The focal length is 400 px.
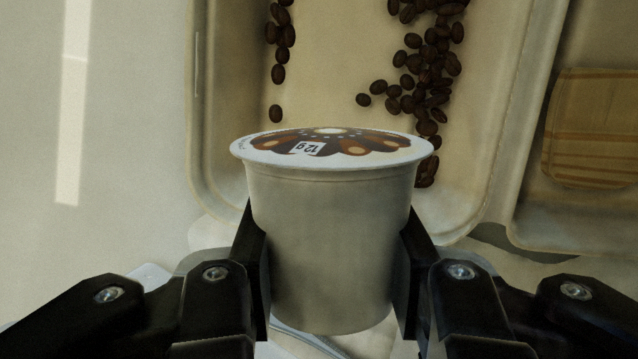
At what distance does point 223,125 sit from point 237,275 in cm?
14.9

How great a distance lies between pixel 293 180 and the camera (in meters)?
0.085

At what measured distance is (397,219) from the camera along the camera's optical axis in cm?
9.4

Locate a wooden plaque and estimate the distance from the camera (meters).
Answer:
(609, 119), 0.226 meters

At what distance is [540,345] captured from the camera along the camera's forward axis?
0.071 meters

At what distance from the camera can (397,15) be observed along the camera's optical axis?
0.225m

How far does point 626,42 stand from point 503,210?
0.381 feet

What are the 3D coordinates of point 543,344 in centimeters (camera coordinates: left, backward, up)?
(-3.9, -7.1, -2.9)

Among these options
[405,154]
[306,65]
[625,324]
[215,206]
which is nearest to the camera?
[625,324]

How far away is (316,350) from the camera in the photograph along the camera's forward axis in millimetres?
276

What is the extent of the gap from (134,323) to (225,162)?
0.154 m

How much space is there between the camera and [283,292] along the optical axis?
0.098 m

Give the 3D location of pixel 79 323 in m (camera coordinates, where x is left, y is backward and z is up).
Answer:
(0.038, -0.063, -0.023)

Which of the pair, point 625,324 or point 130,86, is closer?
point 625,324

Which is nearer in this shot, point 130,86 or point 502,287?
point 502,287

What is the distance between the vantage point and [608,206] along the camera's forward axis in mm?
252

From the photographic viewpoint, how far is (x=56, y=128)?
0.241 metres

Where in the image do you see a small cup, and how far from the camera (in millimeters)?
(321, 284), 93 millimeters

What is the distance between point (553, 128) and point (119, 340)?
233 millimetres
